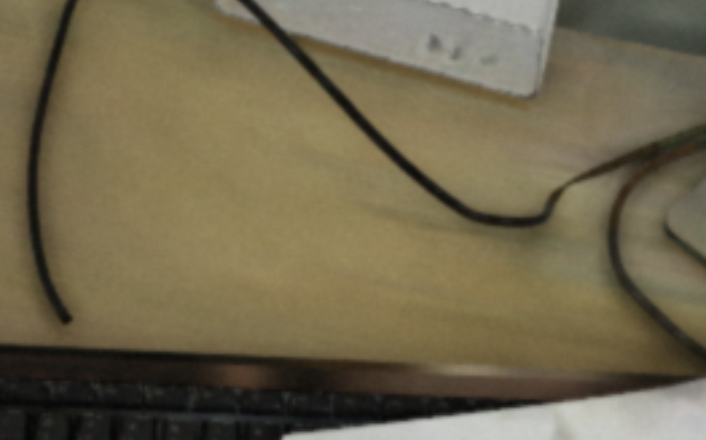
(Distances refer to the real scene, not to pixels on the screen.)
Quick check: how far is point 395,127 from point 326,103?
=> ~4.2 centimetres
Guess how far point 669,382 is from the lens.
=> Around 66.3 centimetres.
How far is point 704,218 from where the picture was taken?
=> Looks like 76.2 centimetres.
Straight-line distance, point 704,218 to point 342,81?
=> Estimated: 21.2 centimetres.
